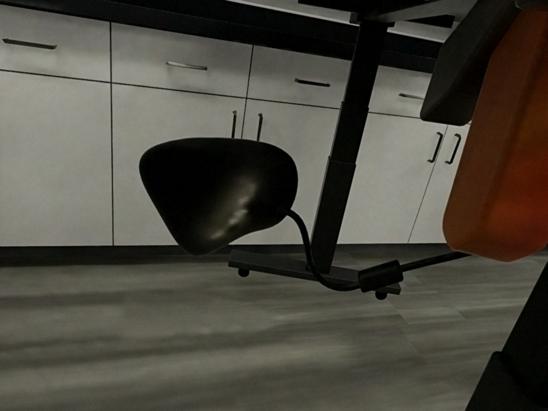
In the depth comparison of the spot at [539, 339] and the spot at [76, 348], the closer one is the spot at [539, 339].
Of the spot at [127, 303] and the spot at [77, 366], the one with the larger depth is the spot at [127, 303].
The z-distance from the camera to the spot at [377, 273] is 0.26 m.
